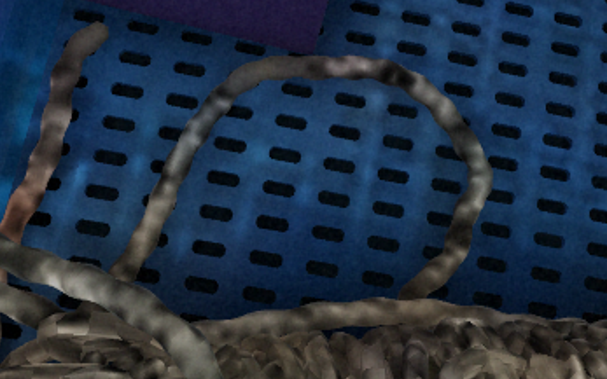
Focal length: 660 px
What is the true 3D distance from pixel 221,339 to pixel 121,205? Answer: about 1.4 inches
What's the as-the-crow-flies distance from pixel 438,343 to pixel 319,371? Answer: about 0.9 inches
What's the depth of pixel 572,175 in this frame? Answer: about 5.8 inches
